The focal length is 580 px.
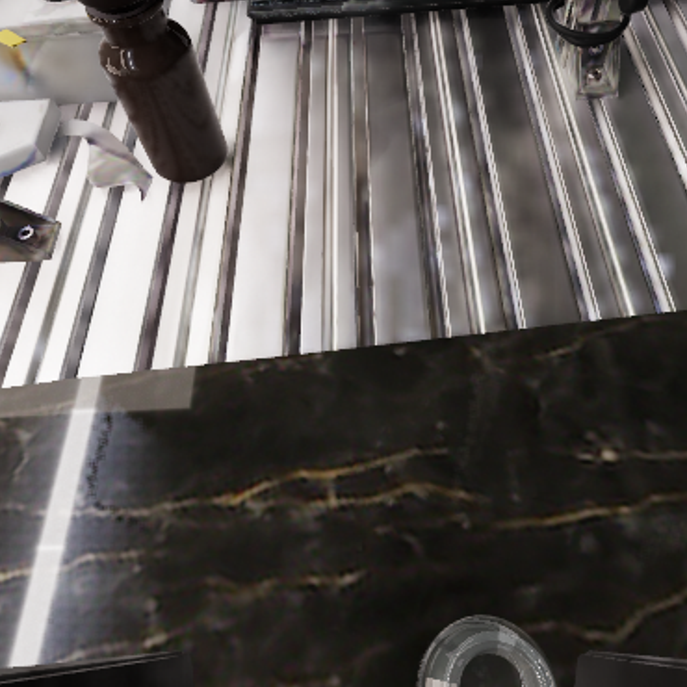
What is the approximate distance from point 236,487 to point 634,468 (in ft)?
0.61

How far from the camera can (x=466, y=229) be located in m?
0.34

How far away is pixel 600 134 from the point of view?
384 millimetres

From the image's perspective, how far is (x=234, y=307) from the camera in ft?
1.08

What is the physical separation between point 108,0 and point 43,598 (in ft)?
0.91

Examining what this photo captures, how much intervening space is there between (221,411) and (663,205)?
0.28m

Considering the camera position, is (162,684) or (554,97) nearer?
(162,684)

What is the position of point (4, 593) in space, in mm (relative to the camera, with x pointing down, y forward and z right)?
(110, 267, -150)

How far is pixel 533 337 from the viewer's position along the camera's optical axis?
30.1 centimetres

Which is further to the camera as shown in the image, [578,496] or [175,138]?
[175,138]

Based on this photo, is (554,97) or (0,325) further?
(554,97)

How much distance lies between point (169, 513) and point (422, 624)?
4.90 inches

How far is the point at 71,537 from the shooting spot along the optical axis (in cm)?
27.6

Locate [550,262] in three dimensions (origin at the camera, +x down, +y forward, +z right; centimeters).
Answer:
(-4.6, 32.3, 11.8)

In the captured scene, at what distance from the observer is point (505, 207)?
13.64 inches

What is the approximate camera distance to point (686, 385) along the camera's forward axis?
27.9cm

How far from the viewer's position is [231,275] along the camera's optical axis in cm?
35.7
